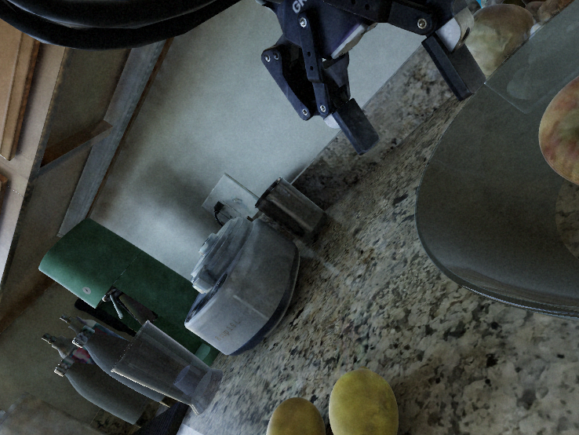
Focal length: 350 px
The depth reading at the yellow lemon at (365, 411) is twenty-six centimetres.
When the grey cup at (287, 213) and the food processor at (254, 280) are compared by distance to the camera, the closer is the food processor.
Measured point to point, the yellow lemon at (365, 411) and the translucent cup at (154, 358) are forty-nine centimetres apart.
